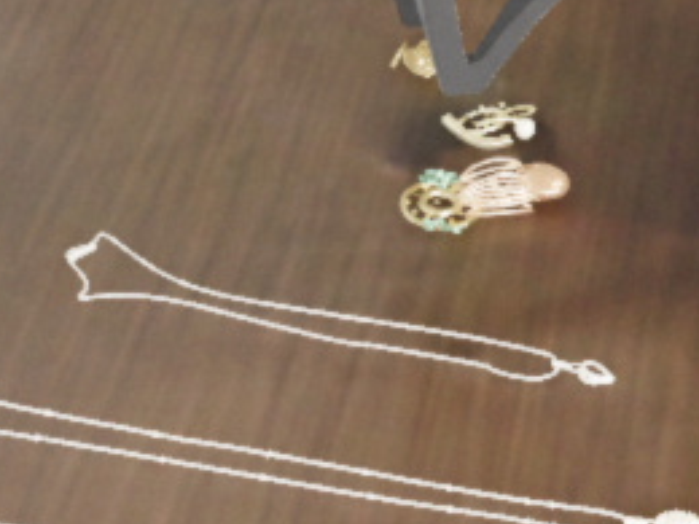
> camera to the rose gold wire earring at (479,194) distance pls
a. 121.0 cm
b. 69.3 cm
b
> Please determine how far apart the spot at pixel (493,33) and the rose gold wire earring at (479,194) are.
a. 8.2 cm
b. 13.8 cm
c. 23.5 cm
a
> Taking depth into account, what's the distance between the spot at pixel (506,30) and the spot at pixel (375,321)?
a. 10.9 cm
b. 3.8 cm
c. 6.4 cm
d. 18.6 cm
a
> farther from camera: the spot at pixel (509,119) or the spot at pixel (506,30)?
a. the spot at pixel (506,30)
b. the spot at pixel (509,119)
b
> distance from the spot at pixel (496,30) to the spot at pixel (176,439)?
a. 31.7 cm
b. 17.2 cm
b
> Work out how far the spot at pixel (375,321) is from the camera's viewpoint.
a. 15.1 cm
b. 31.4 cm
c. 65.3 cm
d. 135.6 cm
c
